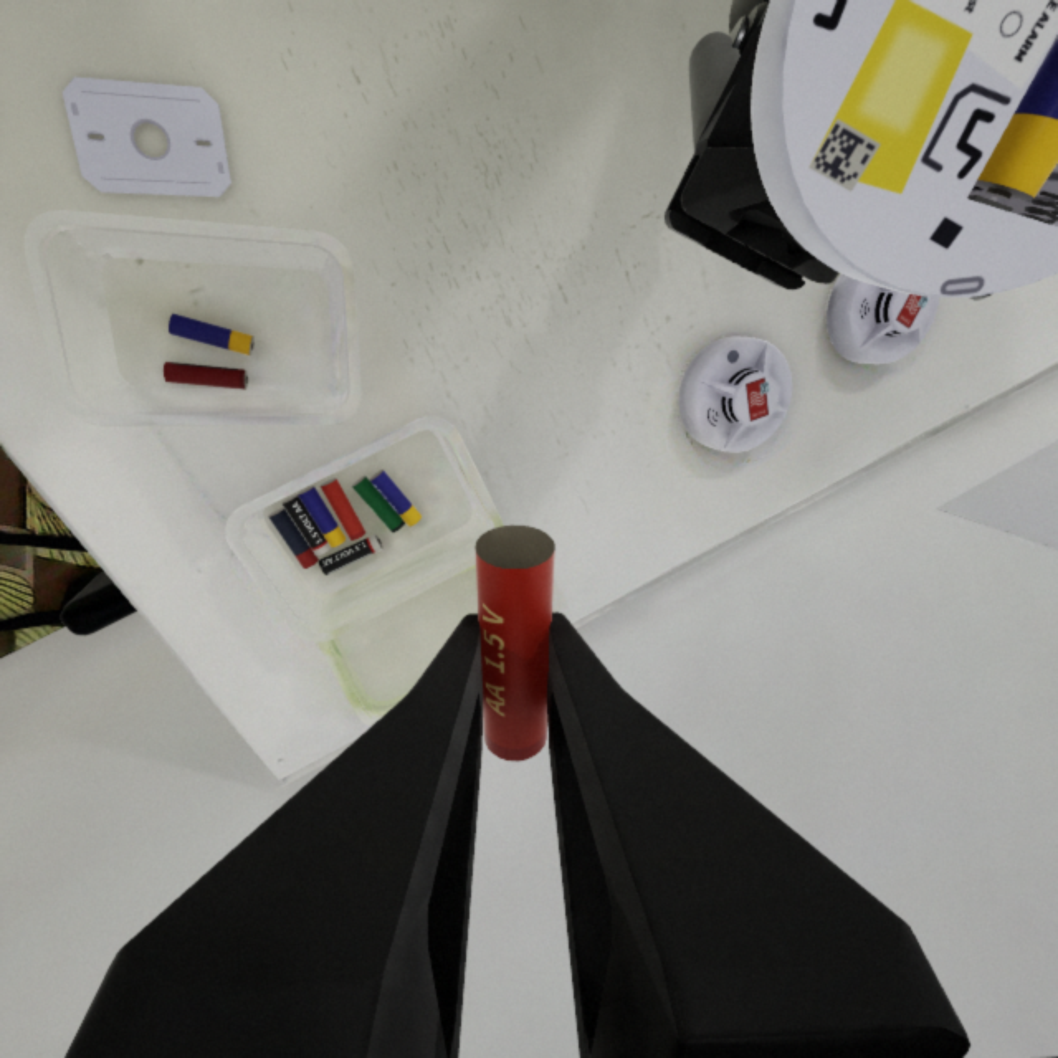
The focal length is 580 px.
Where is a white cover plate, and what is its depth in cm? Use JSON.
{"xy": [152, 103], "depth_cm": 34.4}
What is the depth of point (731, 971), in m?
0.038
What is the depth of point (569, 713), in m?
0.079
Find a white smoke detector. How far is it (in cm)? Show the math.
Pixel: (748, 402)
Opposite edges: (735, 337), (735, 452)
Size in pixels = 452 - 337 = 115 px
True size ≈ 9.5 cm
Depth = focal length × true size / size in pixels = 580 × 9.5 / 115 = 47.9 cm
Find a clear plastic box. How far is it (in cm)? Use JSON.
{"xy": [300, 361], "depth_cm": 41.1}
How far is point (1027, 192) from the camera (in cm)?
12.6
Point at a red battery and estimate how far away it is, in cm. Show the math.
Pixel: (521, 637)
Opposite edges: (481, 643), (548, 643)
Size in pixels = 548 - 481 = 67 px
True size ≈ 1.2 cm
Depth = focal length × true size / size in pixels = 580 × 1.2 / 67 = 10.4 cm
